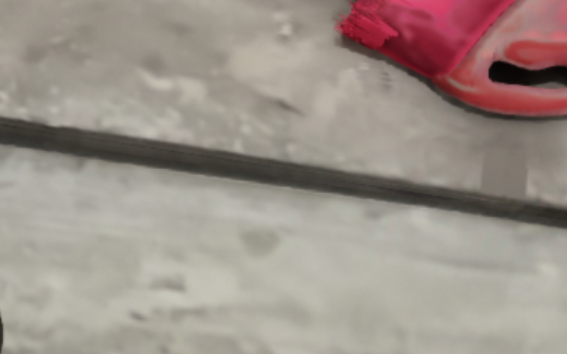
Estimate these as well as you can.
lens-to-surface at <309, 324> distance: 38 cm
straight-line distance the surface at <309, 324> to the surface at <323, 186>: 6 cm
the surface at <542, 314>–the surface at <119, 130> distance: 20 cm
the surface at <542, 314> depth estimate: 40 cm
